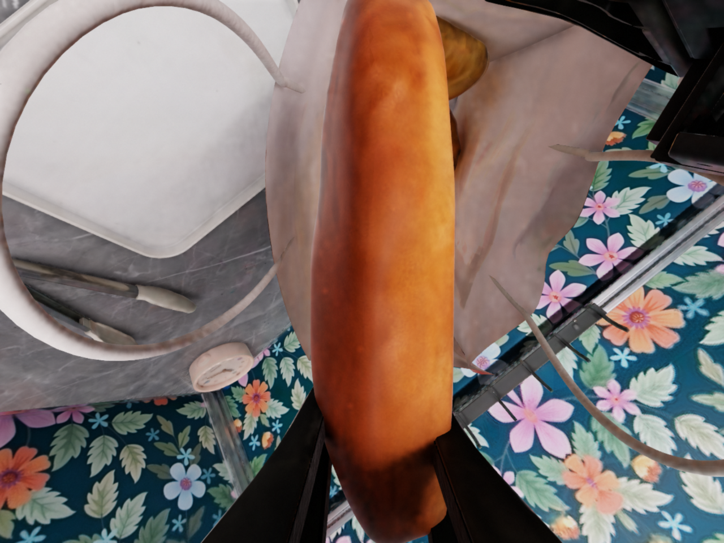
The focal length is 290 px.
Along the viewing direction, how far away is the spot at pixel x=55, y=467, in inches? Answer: 18.2 inches
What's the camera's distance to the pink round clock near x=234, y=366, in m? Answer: 0.642 meters
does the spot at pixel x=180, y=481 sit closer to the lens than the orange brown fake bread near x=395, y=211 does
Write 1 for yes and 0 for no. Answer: 0
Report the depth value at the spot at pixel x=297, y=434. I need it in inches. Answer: 2.8 inches
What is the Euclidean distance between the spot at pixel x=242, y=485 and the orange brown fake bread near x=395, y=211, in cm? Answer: 82.2 centimeters
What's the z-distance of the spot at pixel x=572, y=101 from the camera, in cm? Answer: 14.9 centimeters
